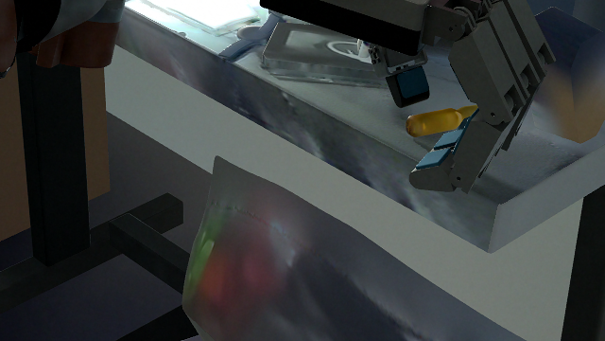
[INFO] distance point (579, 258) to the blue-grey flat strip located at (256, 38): 38 centimetres
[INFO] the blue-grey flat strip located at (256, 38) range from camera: 116 centimetres
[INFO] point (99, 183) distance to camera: 230 centimetres
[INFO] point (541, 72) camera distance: 95 centimetres
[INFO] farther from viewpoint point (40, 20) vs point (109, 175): Point (109, 175)
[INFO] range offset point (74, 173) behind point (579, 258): 73 centimetres
